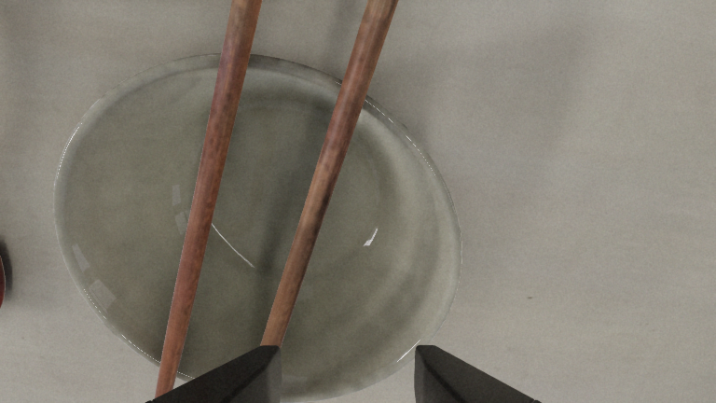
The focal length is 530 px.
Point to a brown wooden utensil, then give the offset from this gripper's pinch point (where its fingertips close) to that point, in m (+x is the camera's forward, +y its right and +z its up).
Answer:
(194, 256), offset (0.047, -0.047, 0.017)

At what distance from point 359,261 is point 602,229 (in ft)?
0.33

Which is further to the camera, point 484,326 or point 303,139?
point 484,326

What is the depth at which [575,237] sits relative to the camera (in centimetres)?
21.8

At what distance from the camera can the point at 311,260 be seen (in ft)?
0.73

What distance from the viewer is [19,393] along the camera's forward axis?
0.29 m

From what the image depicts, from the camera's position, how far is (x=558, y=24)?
7.08 inches

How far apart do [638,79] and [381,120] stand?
105 mm

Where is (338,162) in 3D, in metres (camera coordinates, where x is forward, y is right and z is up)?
(0.140, -0.005, 0.010)

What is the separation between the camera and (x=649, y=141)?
19.7 cm

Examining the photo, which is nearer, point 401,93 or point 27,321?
point 401,93

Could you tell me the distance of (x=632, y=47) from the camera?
0.595 feet

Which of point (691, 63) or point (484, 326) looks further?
point (484, 326)

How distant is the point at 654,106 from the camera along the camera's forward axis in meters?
0.19

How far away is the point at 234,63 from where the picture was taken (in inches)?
5.07

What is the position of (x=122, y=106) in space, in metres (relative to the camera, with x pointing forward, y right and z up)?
(0.148, -0.066, 0.026)

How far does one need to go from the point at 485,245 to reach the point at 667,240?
0.07 metres

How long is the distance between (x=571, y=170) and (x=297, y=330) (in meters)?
0.12
